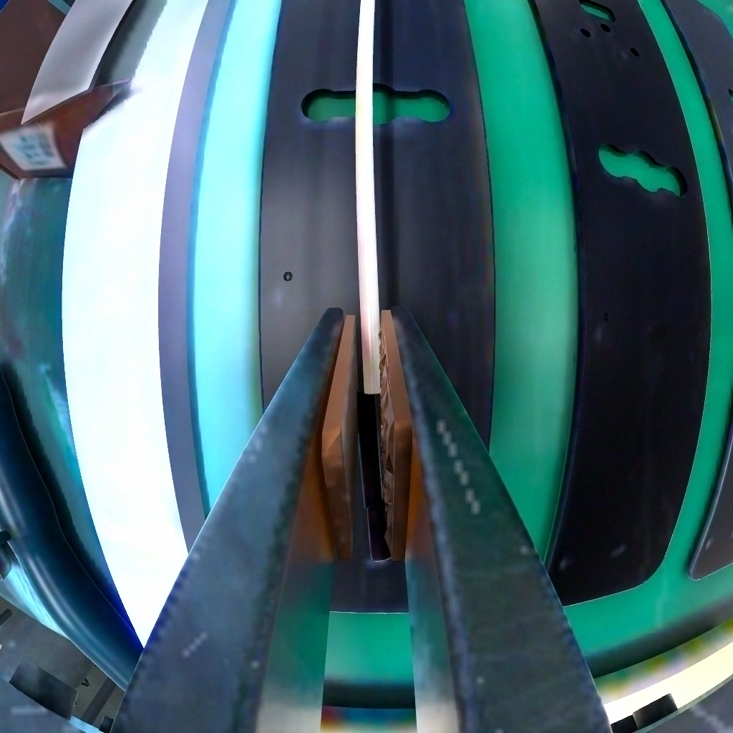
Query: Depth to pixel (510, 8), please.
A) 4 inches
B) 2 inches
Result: A
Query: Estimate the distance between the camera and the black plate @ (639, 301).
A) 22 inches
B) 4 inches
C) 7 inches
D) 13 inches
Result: B
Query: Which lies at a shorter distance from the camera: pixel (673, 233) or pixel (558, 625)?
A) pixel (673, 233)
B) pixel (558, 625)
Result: B
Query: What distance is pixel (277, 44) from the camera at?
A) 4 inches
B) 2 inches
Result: A
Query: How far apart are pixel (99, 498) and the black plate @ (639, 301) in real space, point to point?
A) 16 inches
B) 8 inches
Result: B
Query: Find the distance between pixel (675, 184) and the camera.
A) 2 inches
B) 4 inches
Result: B
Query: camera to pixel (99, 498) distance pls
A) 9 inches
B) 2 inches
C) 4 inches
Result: C
